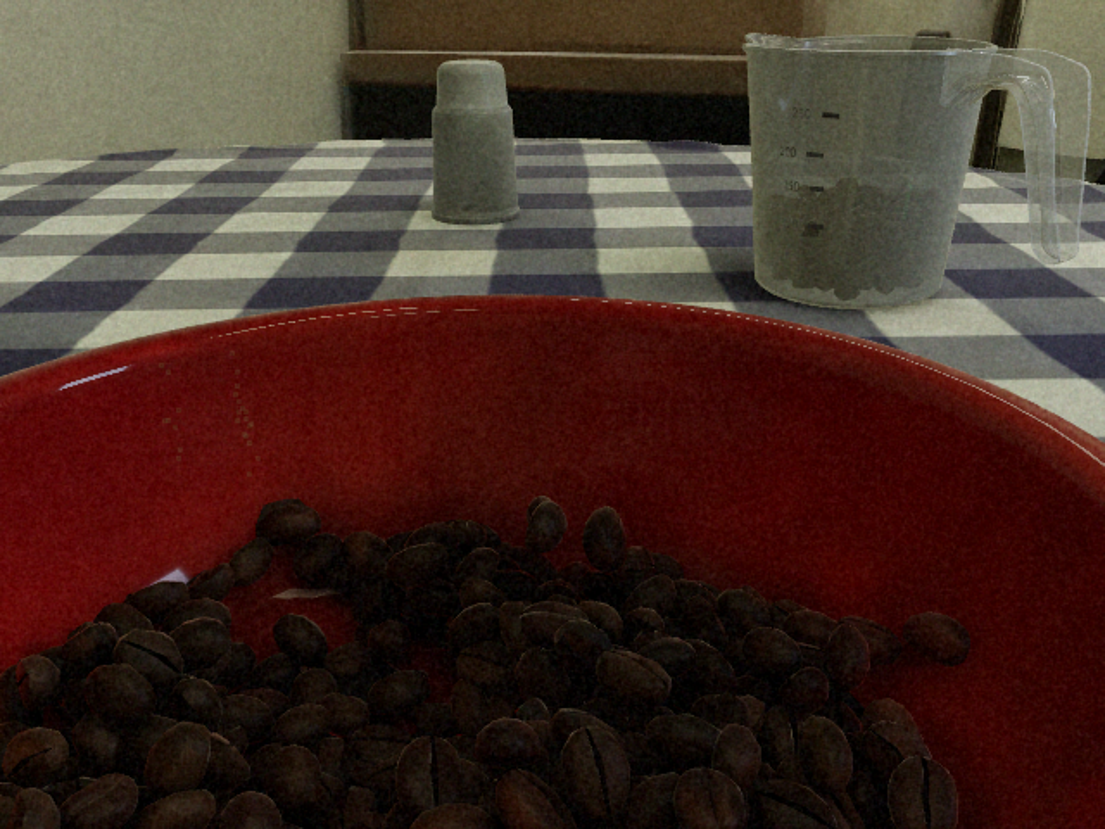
Physically, the stepped cylinder is about 72 millimeters in length.
Looking through the camera, the translucent container located at <836, 173> is about 357 millimeters away.
The span of the stepped cylinder from edge to edge is 37 millimeters.
In the real scene, the translucent container located at <836, 173> and the stepped cylinder located at <468, 139> are separated by 194 millimeters, point to point.
